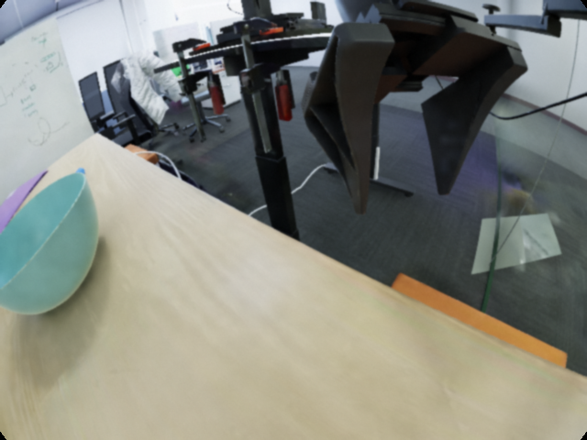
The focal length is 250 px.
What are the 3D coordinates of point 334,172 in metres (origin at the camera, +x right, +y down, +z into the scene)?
(0.270, -0.313, 1.615)

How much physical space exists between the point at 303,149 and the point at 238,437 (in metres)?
1.923

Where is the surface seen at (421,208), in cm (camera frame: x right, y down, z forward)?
(72.2, -6.5, 128.0)

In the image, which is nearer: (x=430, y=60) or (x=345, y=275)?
(x=430, y=60)

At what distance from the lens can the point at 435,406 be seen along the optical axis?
0.089m

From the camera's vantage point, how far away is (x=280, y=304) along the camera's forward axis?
0.149 meters

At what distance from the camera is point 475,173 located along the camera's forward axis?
1462 mm

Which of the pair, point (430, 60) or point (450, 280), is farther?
point (450, 280)

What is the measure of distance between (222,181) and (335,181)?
788 millimetres

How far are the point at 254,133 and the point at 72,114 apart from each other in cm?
78.6

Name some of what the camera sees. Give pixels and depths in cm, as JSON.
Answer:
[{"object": "teal bowl", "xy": [30, 265], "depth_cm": 10.5}, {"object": "white jacket", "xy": [139, 65], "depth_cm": 126.9}]

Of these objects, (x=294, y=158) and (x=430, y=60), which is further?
(x=294, y=158)

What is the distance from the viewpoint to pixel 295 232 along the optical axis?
2.639 ft

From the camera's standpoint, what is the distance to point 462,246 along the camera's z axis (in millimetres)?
1052

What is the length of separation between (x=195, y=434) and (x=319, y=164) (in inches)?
67.36

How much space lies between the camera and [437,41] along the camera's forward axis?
0.089 metres

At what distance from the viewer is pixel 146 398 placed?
0.105 m

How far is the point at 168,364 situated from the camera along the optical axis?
0.403 feet
